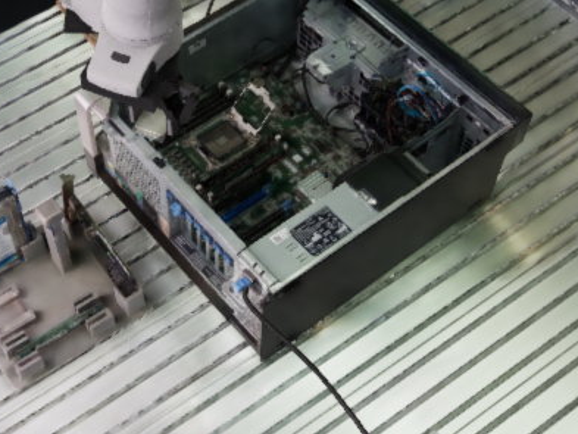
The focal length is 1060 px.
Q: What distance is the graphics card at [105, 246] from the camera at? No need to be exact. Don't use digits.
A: One hundred forty-one centimetres
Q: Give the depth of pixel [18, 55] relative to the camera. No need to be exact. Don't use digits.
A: One hundred seventy-two centimetres
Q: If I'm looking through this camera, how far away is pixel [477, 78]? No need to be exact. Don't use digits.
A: One hundred forty-eight centimetres
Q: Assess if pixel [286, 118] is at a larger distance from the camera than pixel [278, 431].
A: Yes
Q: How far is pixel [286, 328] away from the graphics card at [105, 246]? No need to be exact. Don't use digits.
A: Twenty-seven centimetres
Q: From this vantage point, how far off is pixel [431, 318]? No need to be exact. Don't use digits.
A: One hundred forty-eight centimetres
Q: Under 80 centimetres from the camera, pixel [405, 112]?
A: No
